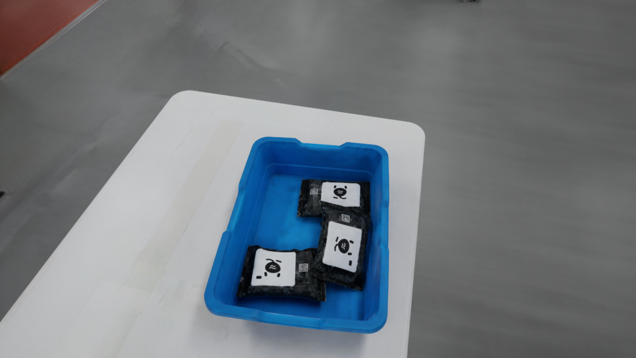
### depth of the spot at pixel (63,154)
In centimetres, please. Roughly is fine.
The camera is 180cm from the spot at pixel (63,154).

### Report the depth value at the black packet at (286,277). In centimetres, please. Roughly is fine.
About 55cm.

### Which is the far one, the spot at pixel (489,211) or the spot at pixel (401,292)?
It would be the spot at pixel (489,211).

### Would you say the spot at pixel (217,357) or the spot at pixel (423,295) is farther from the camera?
That would be the spot at pixel (423,295).

